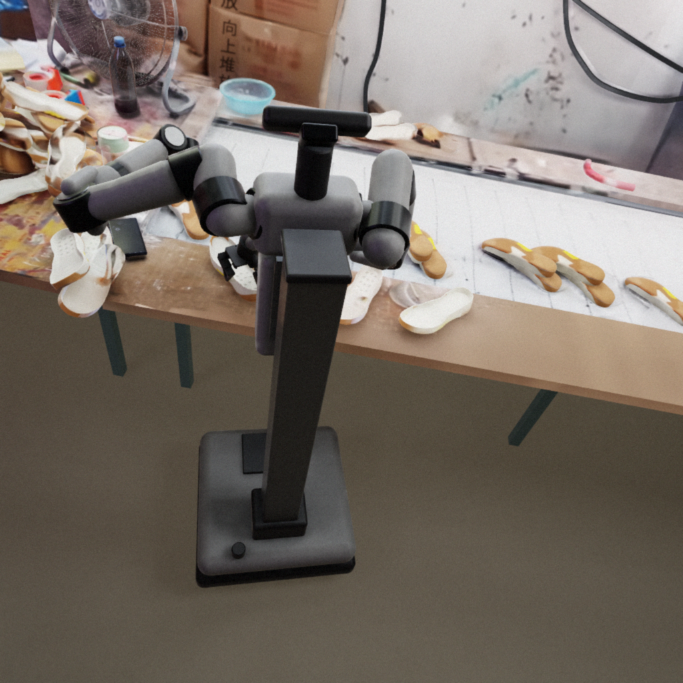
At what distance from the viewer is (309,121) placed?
2.891 feet

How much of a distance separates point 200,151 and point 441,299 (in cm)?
82.3

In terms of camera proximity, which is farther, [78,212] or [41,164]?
[41,164]

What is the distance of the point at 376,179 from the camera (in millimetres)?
1052

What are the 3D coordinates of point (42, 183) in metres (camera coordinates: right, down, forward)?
(-0.906, -0.480, 1.656)

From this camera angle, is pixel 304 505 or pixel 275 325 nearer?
pixel 275 325

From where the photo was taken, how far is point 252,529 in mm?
1584

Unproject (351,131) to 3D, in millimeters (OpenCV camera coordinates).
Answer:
(17, -347, 905)

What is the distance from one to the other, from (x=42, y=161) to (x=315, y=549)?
145.7 cm

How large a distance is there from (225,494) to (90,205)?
1.010 meters

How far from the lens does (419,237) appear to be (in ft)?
5.877

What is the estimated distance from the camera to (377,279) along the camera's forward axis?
1589 millimetres

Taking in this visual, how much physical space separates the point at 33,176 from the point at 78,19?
75.3cm

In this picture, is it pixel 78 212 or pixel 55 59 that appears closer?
pixel 78 212

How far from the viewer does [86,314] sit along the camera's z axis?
1.309 m

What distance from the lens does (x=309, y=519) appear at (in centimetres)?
168.9

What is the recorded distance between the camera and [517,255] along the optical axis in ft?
5.986
